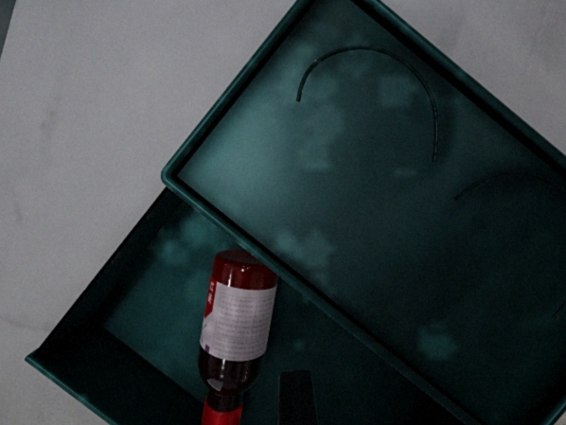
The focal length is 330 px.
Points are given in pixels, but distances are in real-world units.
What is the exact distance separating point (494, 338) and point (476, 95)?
12.9 centimetres

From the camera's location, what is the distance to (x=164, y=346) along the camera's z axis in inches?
9.84

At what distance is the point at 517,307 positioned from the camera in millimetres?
182

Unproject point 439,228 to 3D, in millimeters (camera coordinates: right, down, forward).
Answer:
(83, 8, 177)

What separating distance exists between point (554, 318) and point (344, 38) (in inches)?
7.32

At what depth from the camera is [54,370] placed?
194 mm

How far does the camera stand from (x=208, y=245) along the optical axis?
0.243m

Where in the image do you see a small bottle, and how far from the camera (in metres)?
(239, 290), 0.202 metres

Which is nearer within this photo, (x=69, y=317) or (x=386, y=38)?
(x=386, y=38)

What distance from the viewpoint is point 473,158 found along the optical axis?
17.4 cm

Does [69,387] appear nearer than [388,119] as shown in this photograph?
No

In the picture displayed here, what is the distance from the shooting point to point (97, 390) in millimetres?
203

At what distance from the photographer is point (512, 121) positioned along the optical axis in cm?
16.6

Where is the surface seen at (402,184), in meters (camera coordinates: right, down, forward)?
(0.063, -0.015, 0.175)

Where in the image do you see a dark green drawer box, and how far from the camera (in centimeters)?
(405, 165), 17.4 centimeters

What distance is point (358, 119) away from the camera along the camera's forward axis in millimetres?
171

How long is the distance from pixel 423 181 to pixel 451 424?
16.7 cm

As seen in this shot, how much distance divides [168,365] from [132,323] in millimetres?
41
